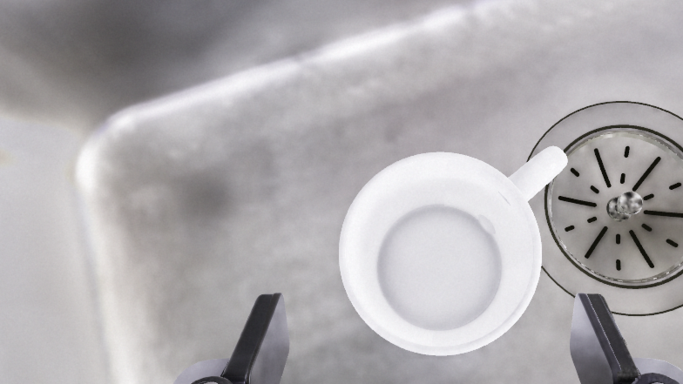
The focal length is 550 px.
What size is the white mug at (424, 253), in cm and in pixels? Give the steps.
True size ≈ 7.0 cm
Endpoints: (339, 258), (541, 248)
Size in the image = √((541 - 339)² + (258 - 248)²) = 202 px
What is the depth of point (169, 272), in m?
0.28
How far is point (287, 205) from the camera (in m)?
0.28
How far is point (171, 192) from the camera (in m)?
0.28
